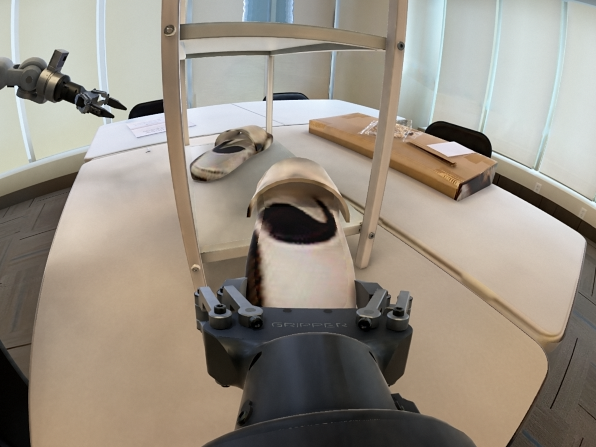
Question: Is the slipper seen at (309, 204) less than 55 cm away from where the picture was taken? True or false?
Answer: True.

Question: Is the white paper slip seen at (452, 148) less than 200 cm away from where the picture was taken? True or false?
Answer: True.

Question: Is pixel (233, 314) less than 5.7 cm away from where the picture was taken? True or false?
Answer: False.

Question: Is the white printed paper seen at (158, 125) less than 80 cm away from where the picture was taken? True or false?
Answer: False.

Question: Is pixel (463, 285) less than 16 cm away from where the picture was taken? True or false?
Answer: False.

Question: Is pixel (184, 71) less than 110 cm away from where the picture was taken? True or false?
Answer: True.

